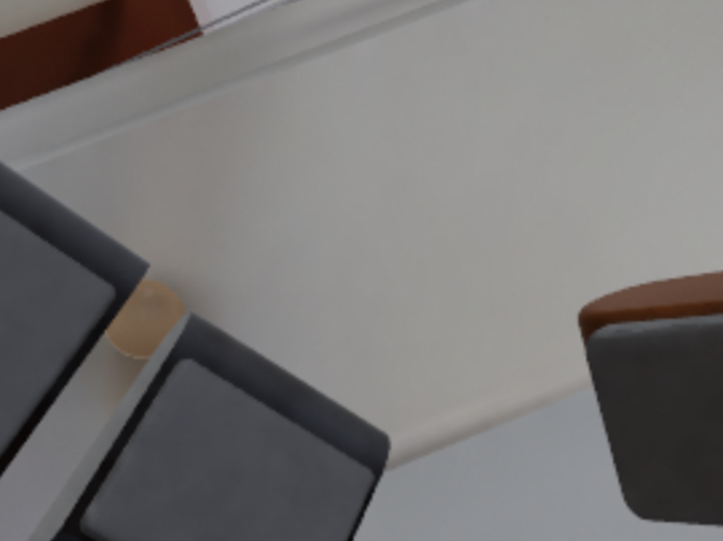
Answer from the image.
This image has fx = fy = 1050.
point <633, 478> distance from lens ... 11.5 cm
camera-to-point <510, 60> distance ... 28.2 cm
point <652, 188> camera distance ... 28.6 cm
point <111, 220> depth from viewpoint ... 28.8 cm
depth at point <145, 520> ... 10.9 cm
distance point <116, 247> to point <111, 220> ... 16.7 cm
farther item, point <199, 220> vs point <116, 247> ... point <199, 220>
